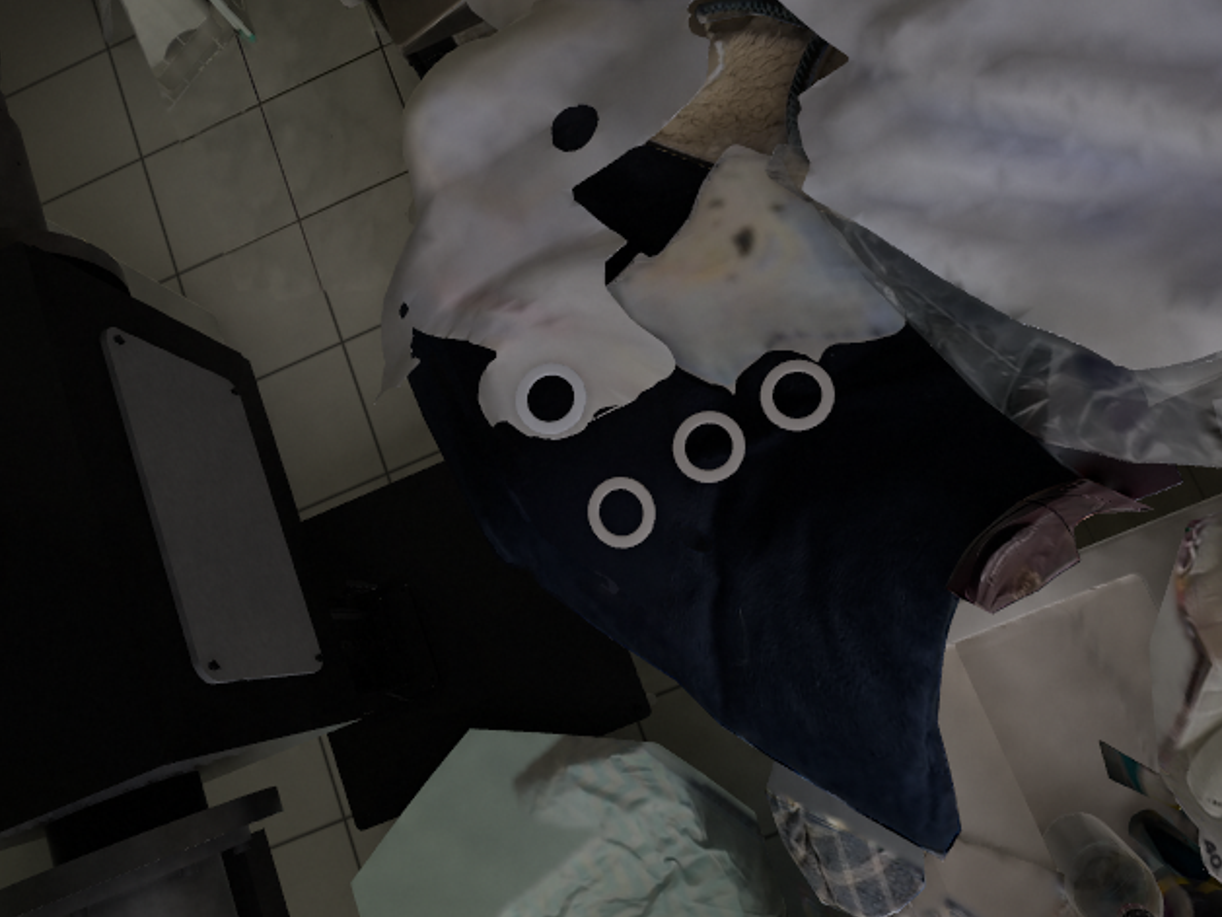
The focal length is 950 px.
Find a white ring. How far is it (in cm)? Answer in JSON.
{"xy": [580, 388], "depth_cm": 74.3}
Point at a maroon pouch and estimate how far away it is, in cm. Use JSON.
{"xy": [1038, 524], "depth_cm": 60.0}
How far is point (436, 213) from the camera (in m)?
0.804
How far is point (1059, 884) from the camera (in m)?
0.911
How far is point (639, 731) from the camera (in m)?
1.772
